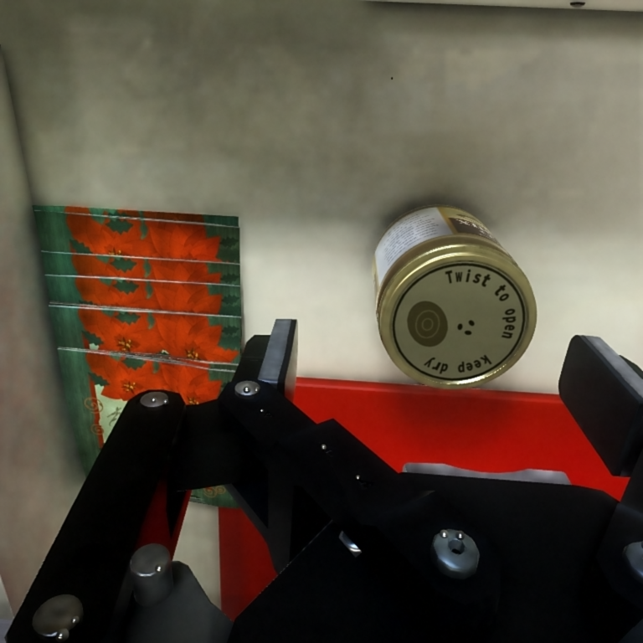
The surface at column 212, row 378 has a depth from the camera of 0.35 m.
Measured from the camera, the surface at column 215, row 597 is 0.47 m away.
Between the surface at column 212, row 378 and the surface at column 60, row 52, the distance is 0.20 m.
